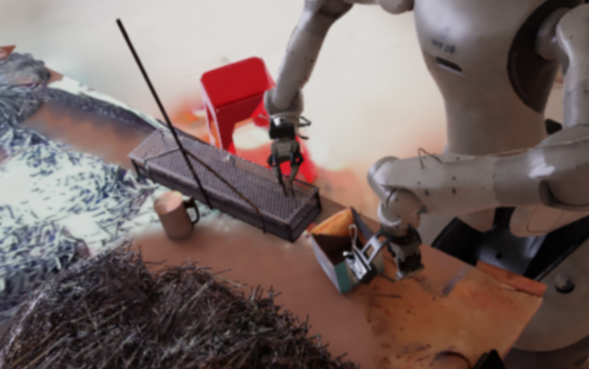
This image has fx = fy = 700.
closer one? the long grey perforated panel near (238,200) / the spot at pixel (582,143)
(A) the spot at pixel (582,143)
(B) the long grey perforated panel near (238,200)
(A)
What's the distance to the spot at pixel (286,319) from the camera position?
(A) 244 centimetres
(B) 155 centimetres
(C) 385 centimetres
(B)
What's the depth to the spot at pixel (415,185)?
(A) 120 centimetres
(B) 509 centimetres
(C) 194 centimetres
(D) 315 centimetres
(A)
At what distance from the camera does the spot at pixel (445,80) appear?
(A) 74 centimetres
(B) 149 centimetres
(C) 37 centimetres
(B)
